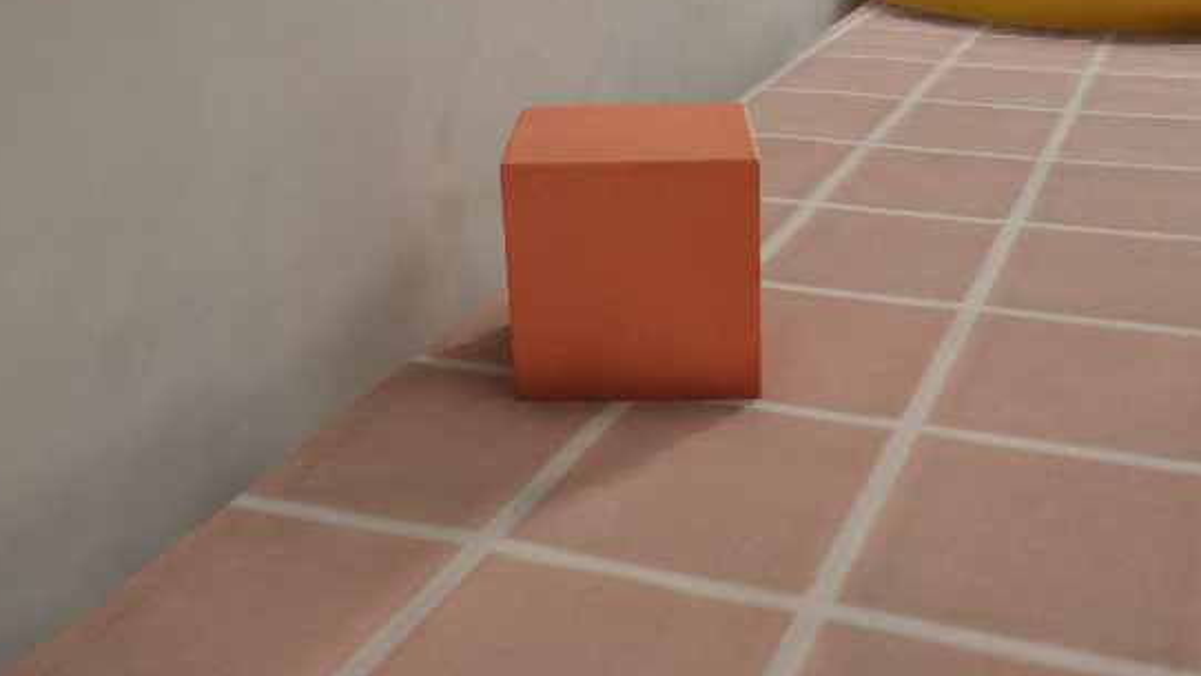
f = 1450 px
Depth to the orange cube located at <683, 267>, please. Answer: 7.7 inches.
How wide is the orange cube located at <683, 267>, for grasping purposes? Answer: 1.3 inches.
